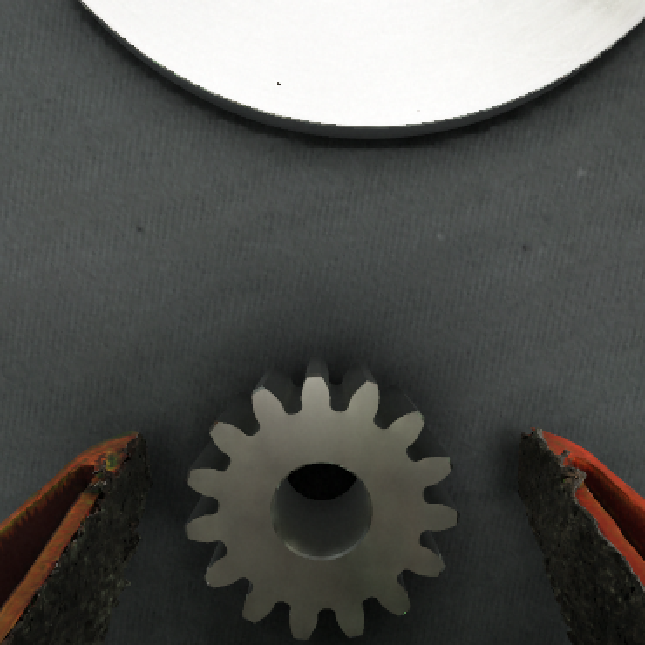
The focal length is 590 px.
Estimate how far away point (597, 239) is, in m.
0.111
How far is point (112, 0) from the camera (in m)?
0.098
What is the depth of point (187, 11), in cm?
9.9
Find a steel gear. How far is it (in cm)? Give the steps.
Pixel: (358, 546)
Edges: (247, 591), (411, 399)
Span in pixels = √((411 − 247)² + (591 − 399)²) = 253 px
Actual span ≈ 4.0 cm
Depth = focal length × actual span ÷ span in pixels = 590 × 4.0 ÷ 253 = 9.3 cm
